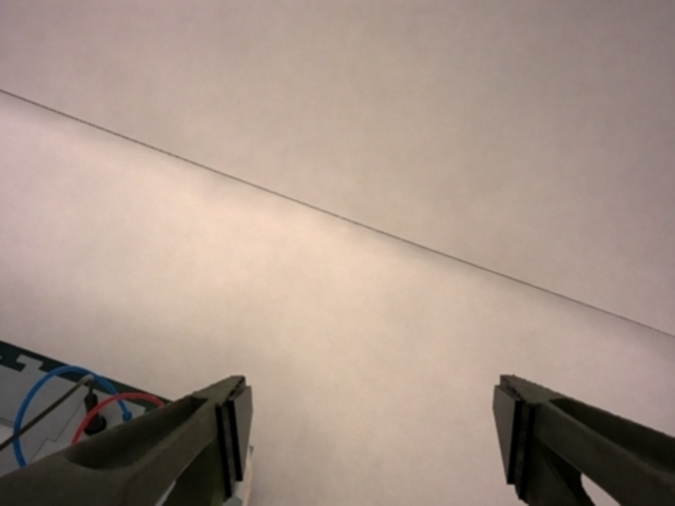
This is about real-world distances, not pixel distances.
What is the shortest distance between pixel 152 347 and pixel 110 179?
8.77 inches

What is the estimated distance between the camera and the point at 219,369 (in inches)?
18.34

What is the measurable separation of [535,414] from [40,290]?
48.1 centimetres

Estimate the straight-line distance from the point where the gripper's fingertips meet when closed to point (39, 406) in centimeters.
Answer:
28.4

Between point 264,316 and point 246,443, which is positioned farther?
point 264,316

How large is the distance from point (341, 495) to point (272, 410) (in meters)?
0.09

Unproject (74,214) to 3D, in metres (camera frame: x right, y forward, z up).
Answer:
(-0.264, 0.556, 0.039)

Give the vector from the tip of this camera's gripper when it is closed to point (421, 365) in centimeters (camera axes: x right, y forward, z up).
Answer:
(6.7, 36.7, -6.2)

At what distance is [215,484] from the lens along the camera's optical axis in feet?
0.39

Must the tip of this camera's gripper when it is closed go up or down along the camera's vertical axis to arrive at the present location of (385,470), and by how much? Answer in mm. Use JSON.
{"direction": "down", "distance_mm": 129}

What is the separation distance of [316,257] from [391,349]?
12.6 cm

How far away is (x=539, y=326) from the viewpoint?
0.56 m

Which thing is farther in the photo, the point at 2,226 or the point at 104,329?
the point at 2,226

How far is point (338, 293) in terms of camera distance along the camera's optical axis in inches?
21.39

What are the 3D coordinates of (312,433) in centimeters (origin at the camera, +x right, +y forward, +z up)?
(-2.0, 44.1, -14.4)

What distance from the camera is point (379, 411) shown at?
46.4cm

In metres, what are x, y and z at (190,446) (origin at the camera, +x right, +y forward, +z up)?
(-0.027, 0.103, -0.036)

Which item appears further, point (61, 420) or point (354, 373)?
point (354, 373)

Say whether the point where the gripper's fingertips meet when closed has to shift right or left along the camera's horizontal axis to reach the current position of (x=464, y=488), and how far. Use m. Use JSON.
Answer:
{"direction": "right", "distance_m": 0.090}

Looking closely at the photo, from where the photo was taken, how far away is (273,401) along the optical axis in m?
0.45

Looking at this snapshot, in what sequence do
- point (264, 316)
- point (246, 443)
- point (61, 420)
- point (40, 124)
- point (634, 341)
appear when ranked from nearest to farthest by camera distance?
point (246, 443), point (61, 420), point (264, 316), point (634, 341), point (40, 124)

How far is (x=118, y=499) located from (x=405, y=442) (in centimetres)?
40.1

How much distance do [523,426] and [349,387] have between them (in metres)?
0.37

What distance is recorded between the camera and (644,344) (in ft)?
1.86

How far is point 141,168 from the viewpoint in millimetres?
619

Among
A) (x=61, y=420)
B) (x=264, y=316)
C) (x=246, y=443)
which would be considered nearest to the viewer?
(x=246, y=443)

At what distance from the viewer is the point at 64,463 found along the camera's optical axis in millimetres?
85
